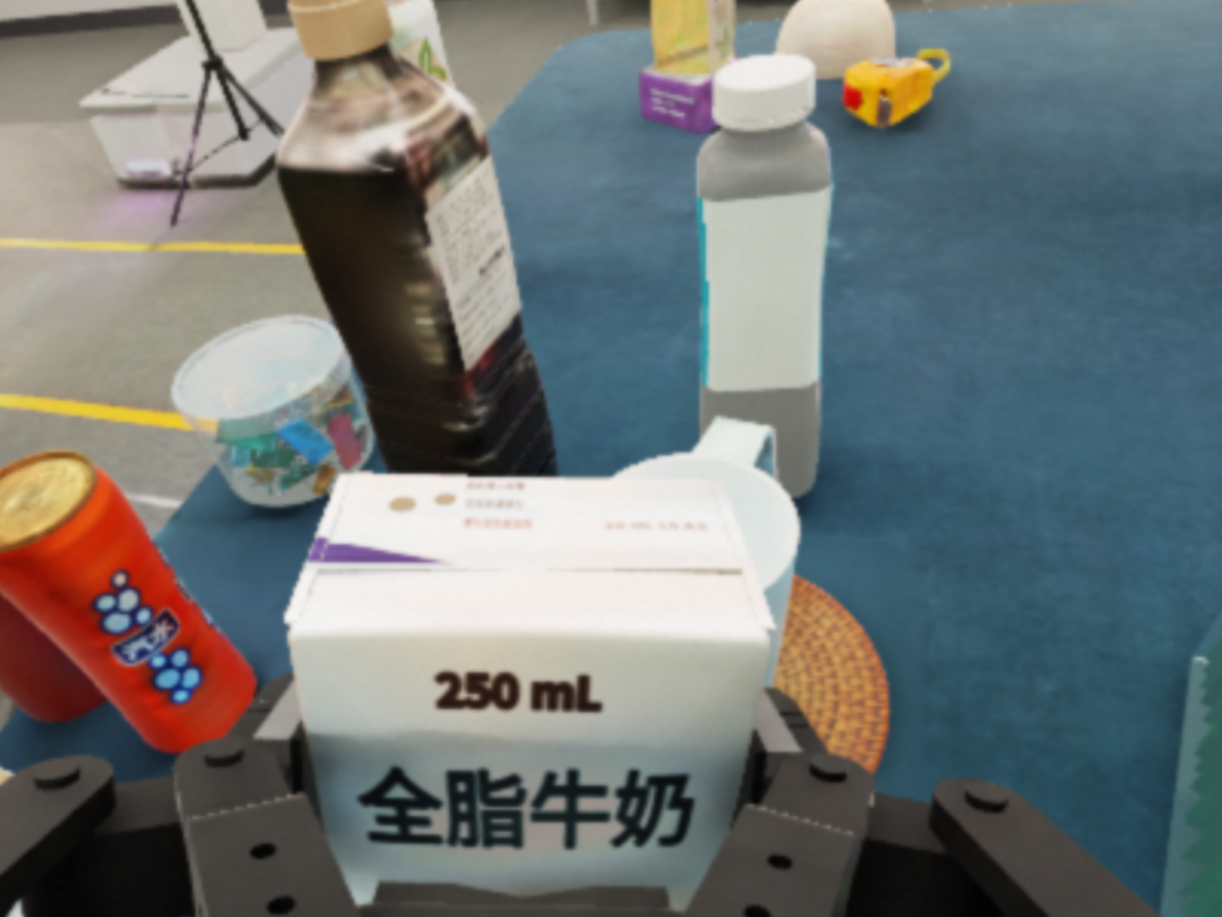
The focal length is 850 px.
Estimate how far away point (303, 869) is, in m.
0.082
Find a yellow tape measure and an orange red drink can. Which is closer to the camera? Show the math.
Yellow tape measure: pixel (884, 84), depth ≈ 69.8 cm
Orange red drink can: pixel (35, 524), depth ≈ 30.5 cm
Comparison: 30.5 < 69.8
Answer: orange red drink can
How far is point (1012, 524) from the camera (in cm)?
42.1
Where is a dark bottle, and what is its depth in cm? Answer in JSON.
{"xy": [365, 209], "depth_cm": 30.4}
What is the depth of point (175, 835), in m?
0.105
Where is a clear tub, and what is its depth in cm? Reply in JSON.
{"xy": [331, 447], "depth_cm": 49.5}
